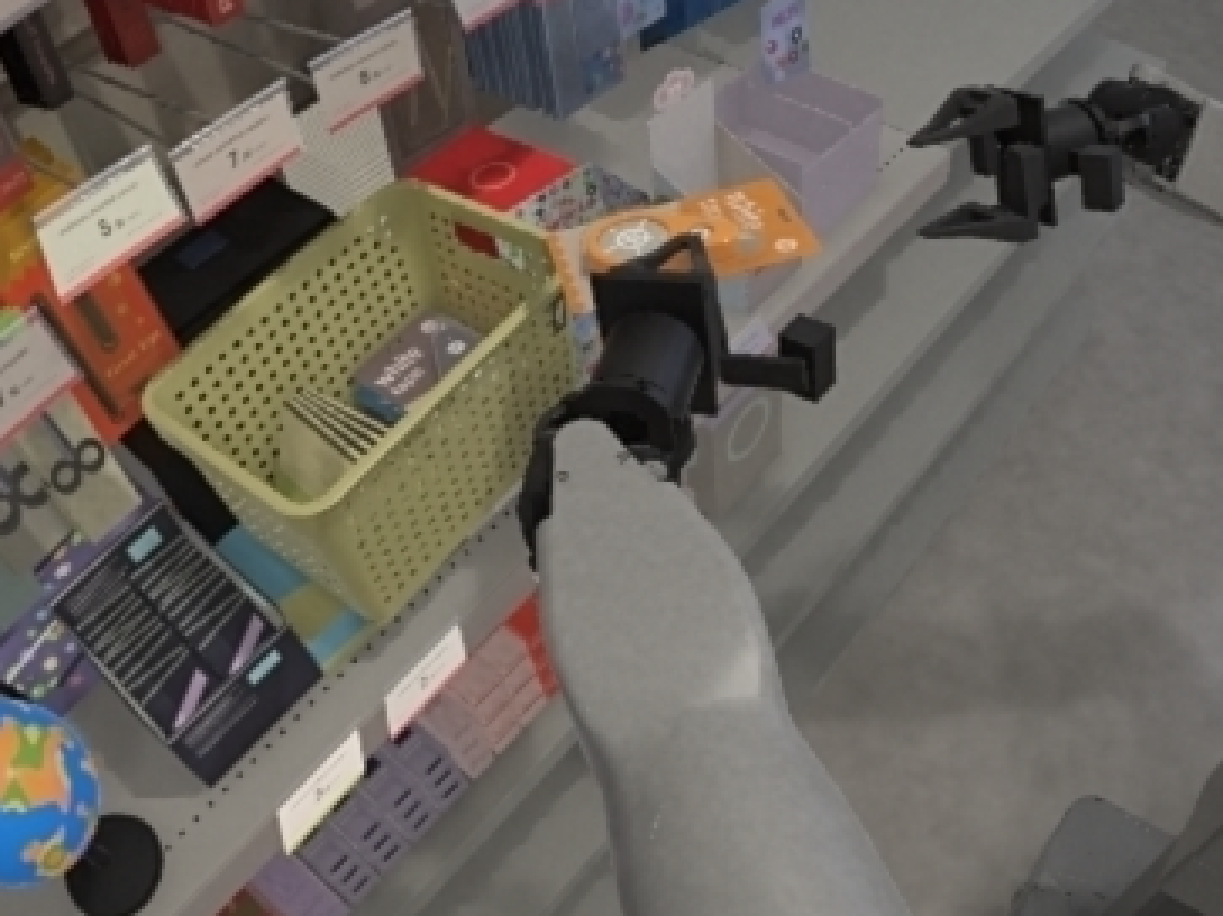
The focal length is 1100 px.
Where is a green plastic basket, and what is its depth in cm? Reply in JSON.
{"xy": [341, 574], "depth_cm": 76.9}
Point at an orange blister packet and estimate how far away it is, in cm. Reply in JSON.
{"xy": [732, 223], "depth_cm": 69.9}
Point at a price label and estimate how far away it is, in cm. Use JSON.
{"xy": [392, 62], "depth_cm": 70.9}
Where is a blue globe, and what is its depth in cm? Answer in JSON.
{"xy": [28, 823], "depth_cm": 59.7}
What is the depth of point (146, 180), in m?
0.57
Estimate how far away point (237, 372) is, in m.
0.83
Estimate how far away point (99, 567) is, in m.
0.81
